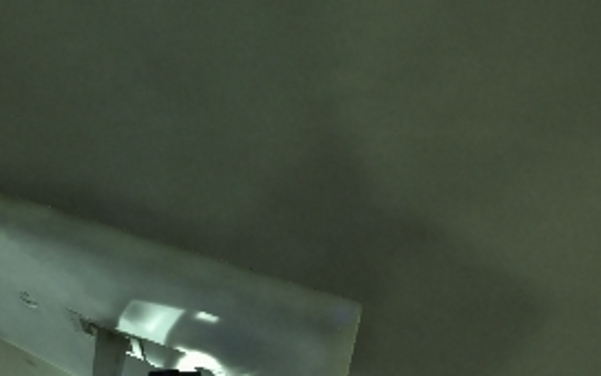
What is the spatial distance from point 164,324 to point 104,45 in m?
0.067

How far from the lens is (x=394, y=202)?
0.233 feet

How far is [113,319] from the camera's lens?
0.111m

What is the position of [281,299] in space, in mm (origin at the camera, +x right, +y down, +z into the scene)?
(-5, 21, 87)

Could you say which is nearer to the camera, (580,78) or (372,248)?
(580,78)

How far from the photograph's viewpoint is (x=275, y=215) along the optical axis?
0.260 feet

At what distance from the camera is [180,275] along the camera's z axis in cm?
9.0

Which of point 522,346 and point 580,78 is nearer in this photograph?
point 580,78

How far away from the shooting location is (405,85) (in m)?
0.059

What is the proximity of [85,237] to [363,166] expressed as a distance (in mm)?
64

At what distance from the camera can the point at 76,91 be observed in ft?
0.241

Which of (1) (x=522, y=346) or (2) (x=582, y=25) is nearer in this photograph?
(2) (x=582, y=25)

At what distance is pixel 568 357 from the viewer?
0.081 m

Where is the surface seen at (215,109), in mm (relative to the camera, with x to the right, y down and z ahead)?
(-14, -12, 68)

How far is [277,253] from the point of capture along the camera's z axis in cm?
8.5

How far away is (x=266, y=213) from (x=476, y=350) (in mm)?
41

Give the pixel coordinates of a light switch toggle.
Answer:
[102,366]
